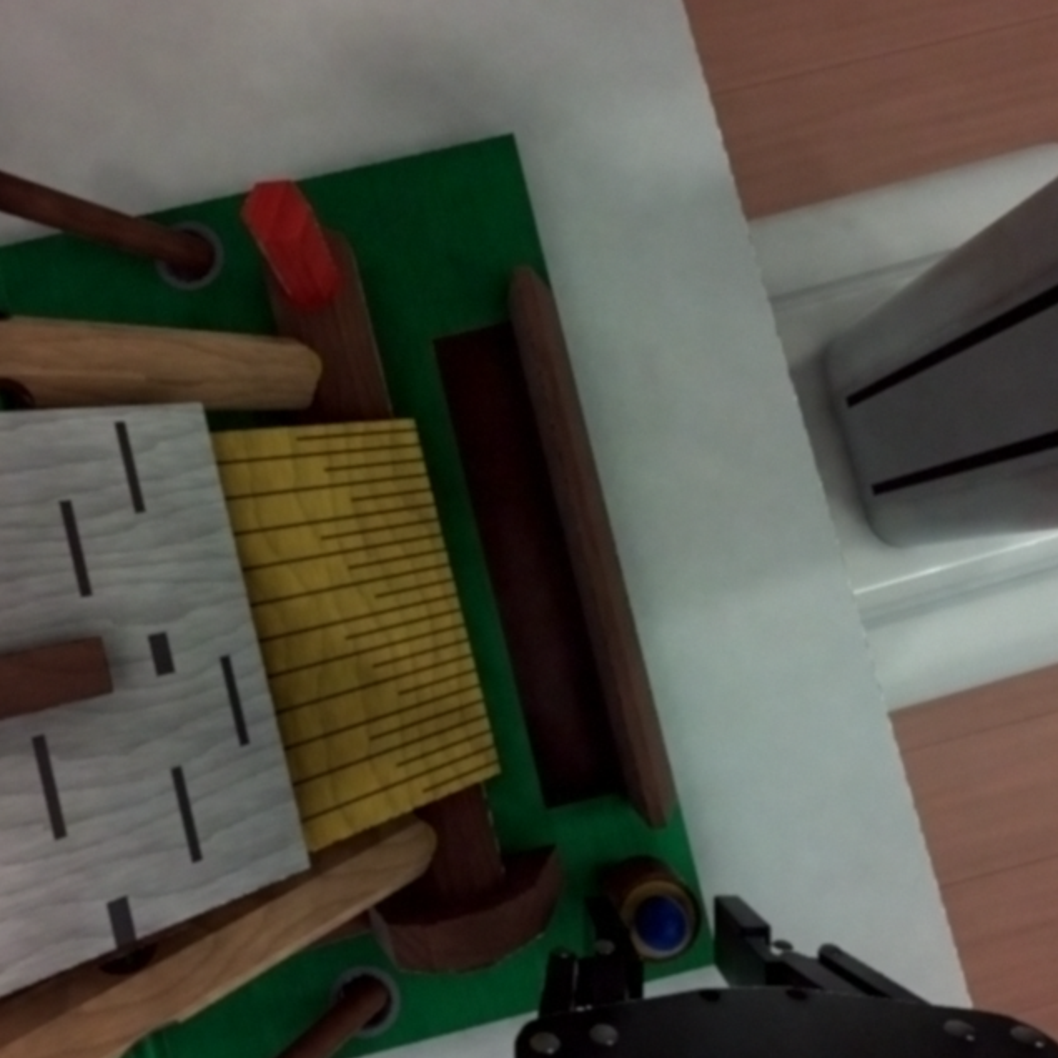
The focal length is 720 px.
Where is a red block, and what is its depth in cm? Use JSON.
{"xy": [280, 225], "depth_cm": 15.3}
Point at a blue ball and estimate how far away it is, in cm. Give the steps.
Location: (656, 920)
Opposite edges: (634, 924), (688, 924)
Apparent size = 688 - 634 = 54 px
True size ≈ 1.4 cm
Depth = focal length × true size / apparent size = 720 × 1.4 / 54 = 18.7 cm
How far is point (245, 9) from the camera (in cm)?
22.6
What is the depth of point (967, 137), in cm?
99.8
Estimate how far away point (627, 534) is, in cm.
22.4
